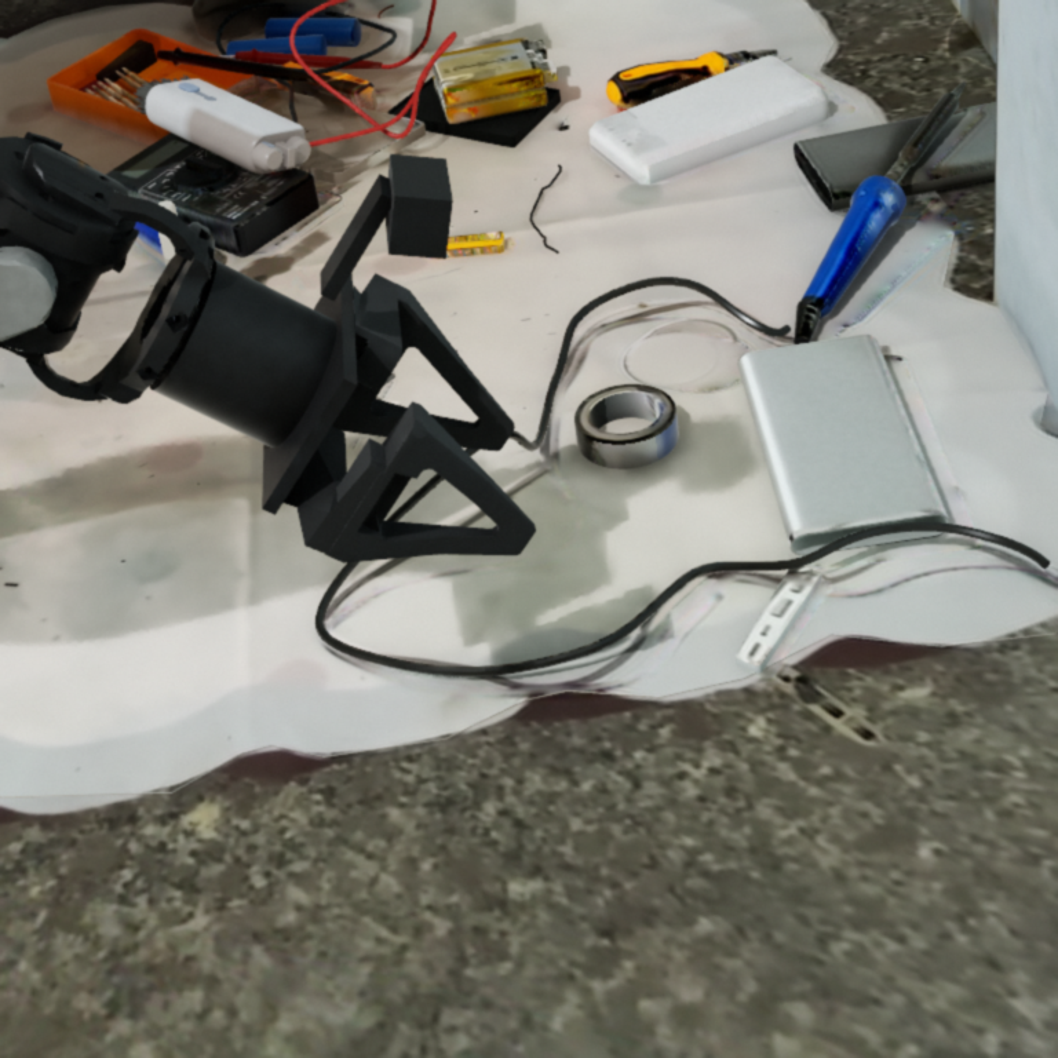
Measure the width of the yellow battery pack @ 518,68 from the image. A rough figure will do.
0.07 m.
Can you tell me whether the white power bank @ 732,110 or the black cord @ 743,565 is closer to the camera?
The black cord.
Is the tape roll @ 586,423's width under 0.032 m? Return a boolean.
False
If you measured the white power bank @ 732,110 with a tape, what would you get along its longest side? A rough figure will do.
0.14 m.
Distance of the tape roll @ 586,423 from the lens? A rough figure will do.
1.12 m.
